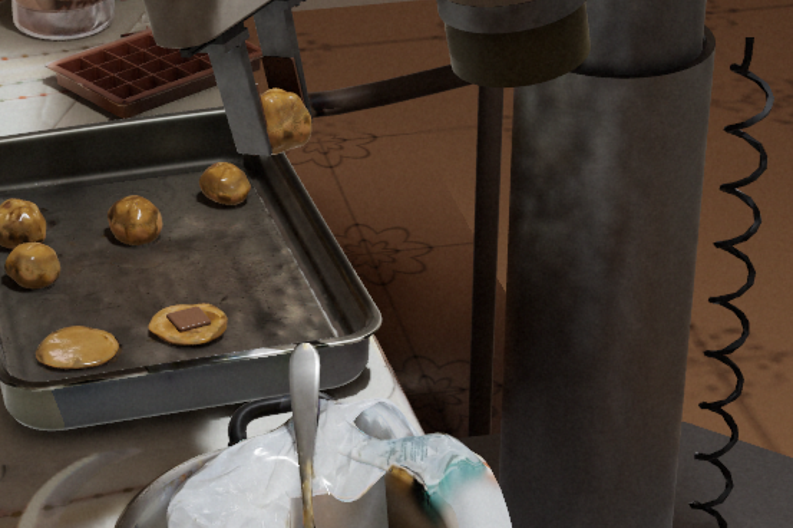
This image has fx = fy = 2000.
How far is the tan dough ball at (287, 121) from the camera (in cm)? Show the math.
Actual size ≈ 3.9 cm
Edge pixels: (280, 89), (294, 147)
Size in the image = √((294 − 280)² + (147 − 89)²) = 60 px
Depth = focal length × actual size / size in the image = 2000 × 3.9 / 60 = 130.0 cm
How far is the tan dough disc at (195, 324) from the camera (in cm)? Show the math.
Actual size ≈ 6.1 cm
Edge pixels: (149, 324), (226, 324)
Size in the image = 226 − 149 = 77 px
Depth = focal length × actual size / size in the image = 2000 × 6.1 / 77 = 158.4 cm
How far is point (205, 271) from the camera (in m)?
1.67
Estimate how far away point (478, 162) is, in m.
2.32
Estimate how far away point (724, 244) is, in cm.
168.7
